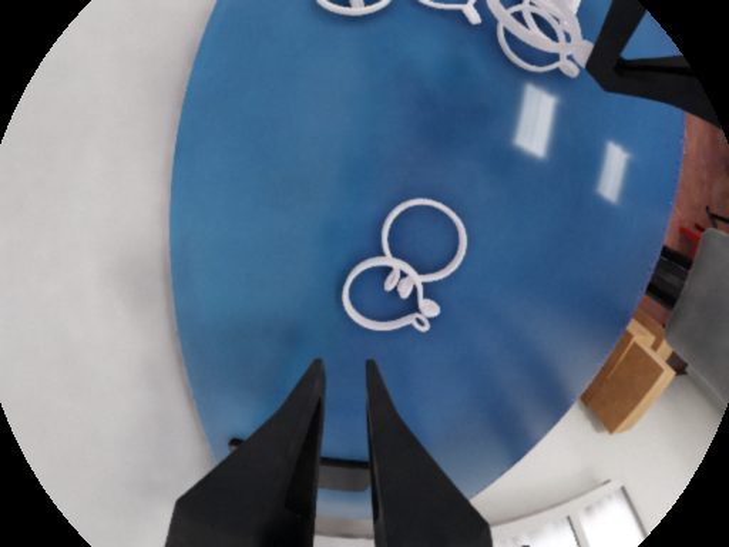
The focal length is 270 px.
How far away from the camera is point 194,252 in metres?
0.14

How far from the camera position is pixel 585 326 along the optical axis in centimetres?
17.1

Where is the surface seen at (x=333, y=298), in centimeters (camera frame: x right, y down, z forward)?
(-1.8, 1.5, 15.6)

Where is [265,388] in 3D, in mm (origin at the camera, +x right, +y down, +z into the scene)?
(-78, 91, 188)

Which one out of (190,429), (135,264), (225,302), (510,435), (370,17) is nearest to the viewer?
(370,17)

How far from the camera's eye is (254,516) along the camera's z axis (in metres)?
0.03

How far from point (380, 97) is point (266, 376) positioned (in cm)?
19.8

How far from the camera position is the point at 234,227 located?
0.14 meters

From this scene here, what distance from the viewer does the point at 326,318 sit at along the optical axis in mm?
162

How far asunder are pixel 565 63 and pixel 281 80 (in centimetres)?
15.9

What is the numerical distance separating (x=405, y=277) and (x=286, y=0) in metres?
0.18

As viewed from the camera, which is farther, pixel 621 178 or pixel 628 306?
pixel 628 306

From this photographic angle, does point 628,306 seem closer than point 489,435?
Yes

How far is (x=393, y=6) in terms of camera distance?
0.296ft

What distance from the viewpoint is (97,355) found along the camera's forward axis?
8.7cm

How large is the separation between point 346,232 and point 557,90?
15.9 centimetres

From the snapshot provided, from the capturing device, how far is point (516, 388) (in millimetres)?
195

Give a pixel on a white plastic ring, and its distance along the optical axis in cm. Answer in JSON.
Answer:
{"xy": [537, 42], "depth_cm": 5.5}
